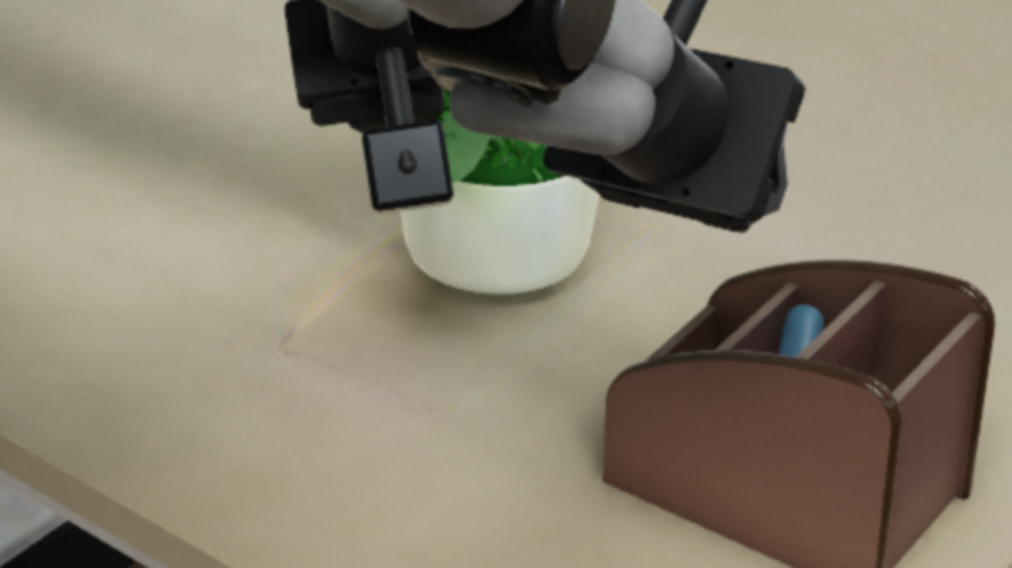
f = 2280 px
Question: Is the brown organizer's width under 13 inches?
1: Yes
2: No
Answer: 1: Yes

Question: What is the depth value of the brown organizer?
1: 27.7 inches
2: 11.8 inches
3: 42.4 inches
4: 18.1 inches
Answer: 3: 42.4 inches

